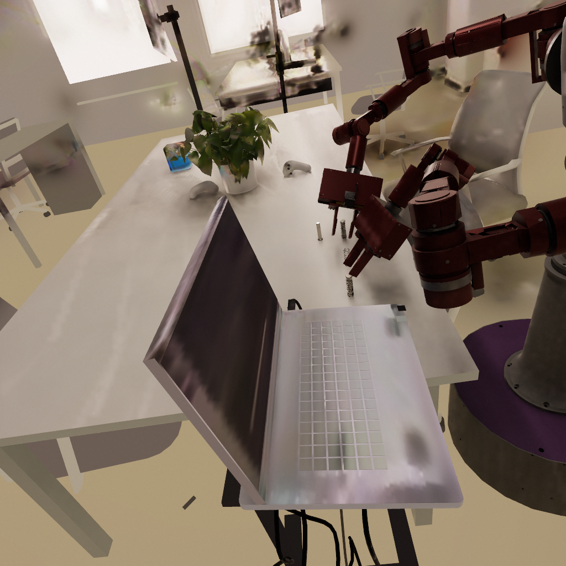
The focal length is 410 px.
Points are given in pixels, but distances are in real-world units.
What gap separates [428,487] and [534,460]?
2.633 ft

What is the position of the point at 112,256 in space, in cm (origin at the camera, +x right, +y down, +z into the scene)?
(-61.5, -9.5, 146.7)

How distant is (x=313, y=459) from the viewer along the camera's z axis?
51.8 cm

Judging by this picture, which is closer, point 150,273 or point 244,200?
point 150,273

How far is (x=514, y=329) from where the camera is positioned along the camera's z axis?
141.3cm

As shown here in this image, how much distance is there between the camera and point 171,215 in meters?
1.679

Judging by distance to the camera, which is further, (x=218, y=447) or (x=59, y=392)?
(x=59, y=392)

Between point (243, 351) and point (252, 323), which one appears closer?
point (243, 351)

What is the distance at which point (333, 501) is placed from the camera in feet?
1.546

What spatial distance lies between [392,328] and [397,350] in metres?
0.055

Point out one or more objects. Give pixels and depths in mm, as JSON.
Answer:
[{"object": "green plant", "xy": [238, 167], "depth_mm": 1571}, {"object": "laptop", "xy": [223, 331], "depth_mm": 499}]

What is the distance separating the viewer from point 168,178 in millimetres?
2097

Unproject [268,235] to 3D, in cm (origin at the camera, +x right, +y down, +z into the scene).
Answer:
(-5.0, -16.0, 137.9)

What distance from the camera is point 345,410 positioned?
1.887 feet

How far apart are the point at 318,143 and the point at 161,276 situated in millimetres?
1225

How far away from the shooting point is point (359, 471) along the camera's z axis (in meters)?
0.498

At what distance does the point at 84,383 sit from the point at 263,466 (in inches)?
24.67

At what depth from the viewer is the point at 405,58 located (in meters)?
1.237
